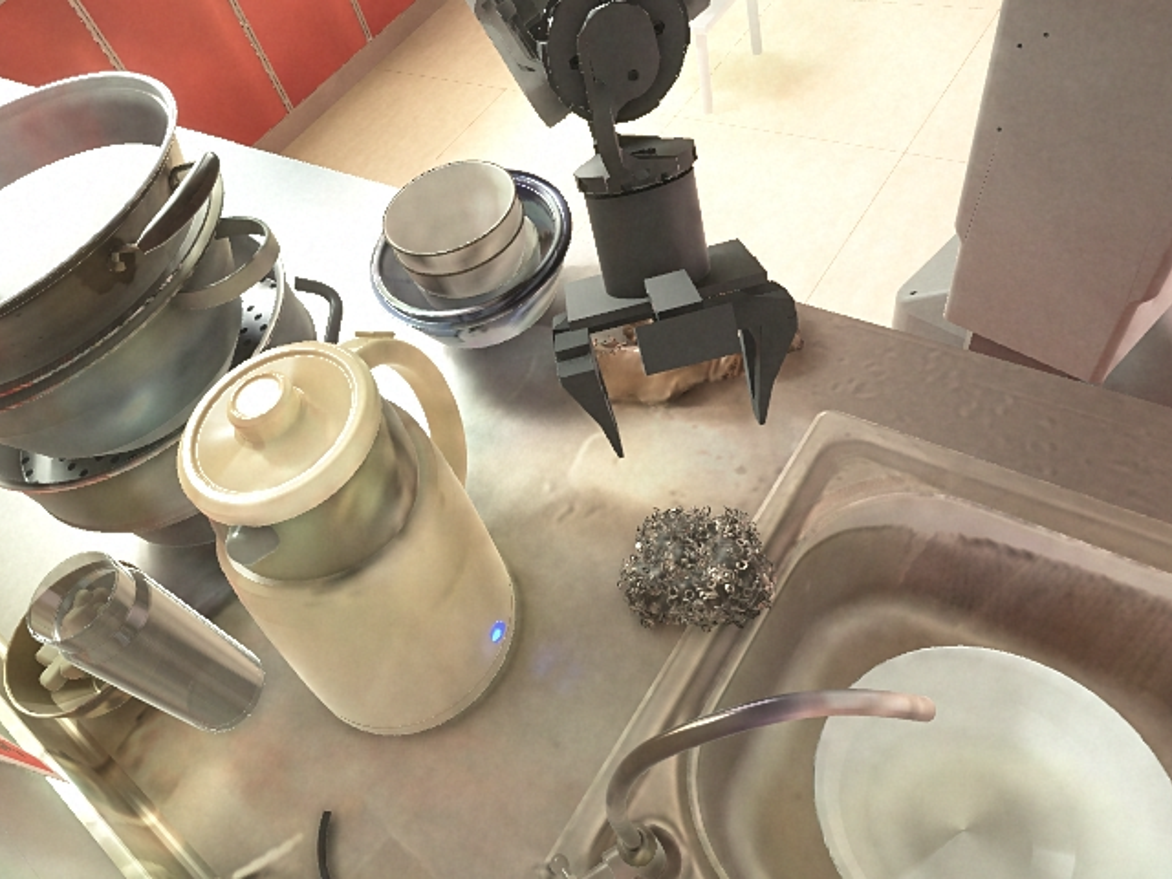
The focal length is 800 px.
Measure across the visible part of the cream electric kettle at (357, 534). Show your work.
True span: about 14.3 cm
Opposite edges: (236, 594), (464, 482)
Apparent span = sqrt((464 - 236)^2 + (594 - 482)^2) = 254 px
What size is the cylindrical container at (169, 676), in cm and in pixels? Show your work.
True span: about 17.3 cm
Opposite edges: (40, 582), (259, 699)
Apparent span = sqrt((259 - 40)^2 + (699 - 582)^2) = 248 px
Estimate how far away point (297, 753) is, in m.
0.550
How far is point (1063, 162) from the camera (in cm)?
67.2
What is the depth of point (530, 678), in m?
0.536
